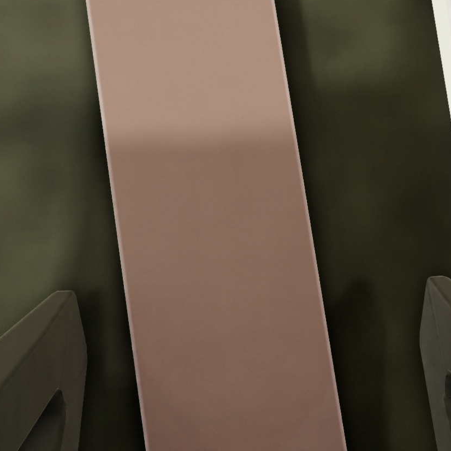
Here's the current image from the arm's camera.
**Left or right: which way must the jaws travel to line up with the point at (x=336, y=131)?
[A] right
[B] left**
[A]

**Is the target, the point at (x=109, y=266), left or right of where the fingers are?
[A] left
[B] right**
[A]

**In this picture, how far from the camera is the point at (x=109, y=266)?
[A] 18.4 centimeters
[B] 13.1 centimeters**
[B]

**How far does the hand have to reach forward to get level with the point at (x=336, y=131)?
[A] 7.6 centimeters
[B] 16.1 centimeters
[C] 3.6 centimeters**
[C]

